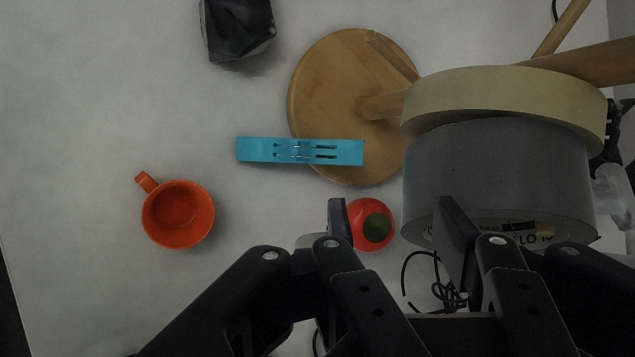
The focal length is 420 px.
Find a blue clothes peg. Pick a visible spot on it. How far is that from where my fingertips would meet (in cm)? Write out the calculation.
Where the fingertips would meet: at (388, 217), depth ≈ 17.3 cm
Blue clothes peg: at (294, 150), depth ≈ 38.3 cm
Forward = object depth - fingertip depth = 38.3 - 17.3 = 21.0 cm
Right of the fingertips ≈ -5.0 cm
Down from the fingertips ≈ -4.2 cm
Distance = √(forward² + right² + down²) = √(21.0² + (-5.0)² + (-4.2)²) = 22.0 cm
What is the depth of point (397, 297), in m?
0.483
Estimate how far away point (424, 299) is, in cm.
49.9
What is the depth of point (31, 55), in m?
0.333
